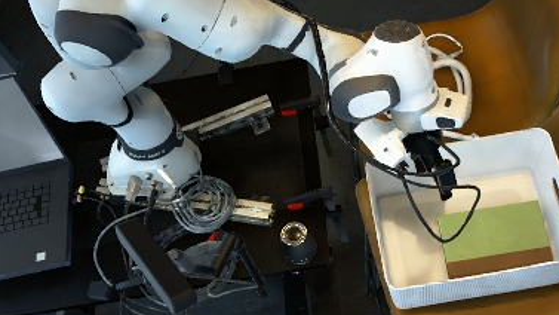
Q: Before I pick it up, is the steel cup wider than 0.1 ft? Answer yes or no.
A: yes
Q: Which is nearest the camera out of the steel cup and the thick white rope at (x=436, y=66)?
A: steel cup
